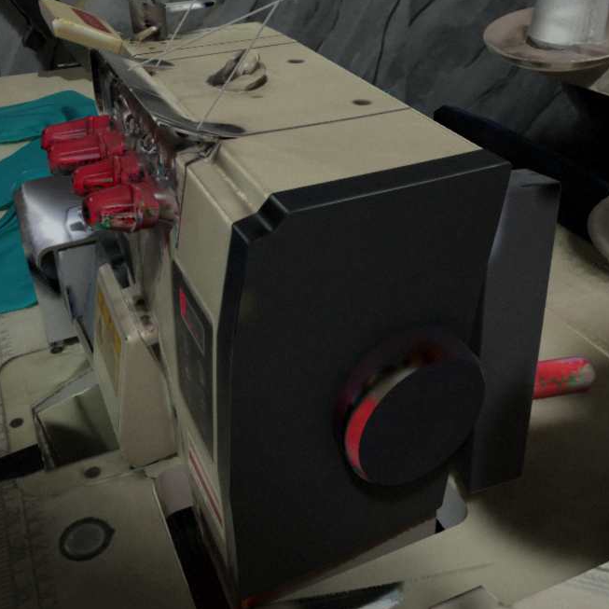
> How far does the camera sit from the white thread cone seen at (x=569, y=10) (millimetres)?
462 millimetres.
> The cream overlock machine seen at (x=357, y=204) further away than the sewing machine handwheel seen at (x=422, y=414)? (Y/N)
N.
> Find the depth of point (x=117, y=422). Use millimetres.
398 millimetres.
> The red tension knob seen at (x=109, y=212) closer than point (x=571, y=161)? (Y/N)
Y.
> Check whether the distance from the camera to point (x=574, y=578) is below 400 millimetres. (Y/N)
Y.
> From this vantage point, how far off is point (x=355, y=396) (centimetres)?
28.8 centimetres.
